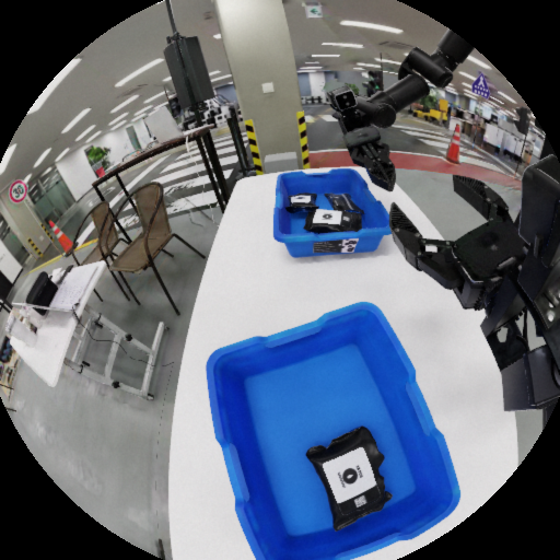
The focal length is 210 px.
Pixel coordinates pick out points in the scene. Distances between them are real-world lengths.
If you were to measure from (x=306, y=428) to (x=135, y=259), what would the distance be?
1.364 metres

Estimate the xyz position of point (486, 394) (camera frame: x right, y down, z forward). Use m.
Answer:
(0.345, 0.191, 0.187)

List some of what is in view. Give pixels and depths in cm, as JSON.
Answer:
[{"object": "chair", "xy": [150, 197], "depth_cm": 119.8}, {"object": "black packet", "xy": [348, 202], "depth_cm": 49.2}, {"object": "table", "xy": [62, 331], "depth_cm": 47.9}]

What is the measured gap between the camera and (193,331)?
1.184 feet

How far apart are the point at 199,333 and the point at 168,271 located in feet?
5.029

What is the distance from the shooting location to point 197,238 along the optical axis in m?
1.870

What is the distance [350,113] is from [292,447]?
1.994ft

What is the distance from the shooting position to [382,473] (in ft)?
0.555

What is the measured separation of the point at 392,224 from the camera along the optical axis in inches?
8.10

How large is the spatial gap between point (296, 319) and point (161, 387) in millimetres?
1158

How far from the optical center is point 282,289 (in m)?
0.394

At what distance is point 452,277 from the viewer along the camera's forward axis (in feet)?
0.448

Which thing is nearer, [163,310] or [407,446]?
[407,446]

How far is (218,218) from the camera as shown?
6.706 ft

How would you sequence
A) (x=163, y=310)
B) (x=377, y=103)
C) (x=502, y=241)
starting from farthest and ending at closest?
(x=163, y=310) → (x=377, y=103) → (x=502, y=241)

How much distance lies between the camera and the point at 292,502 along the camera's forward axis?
162 mm

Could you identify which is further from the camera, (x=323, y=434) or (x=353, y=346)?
(x=353, y=346)

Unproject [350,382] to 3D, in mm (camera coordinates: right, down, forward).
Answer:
(102, 148, 266)
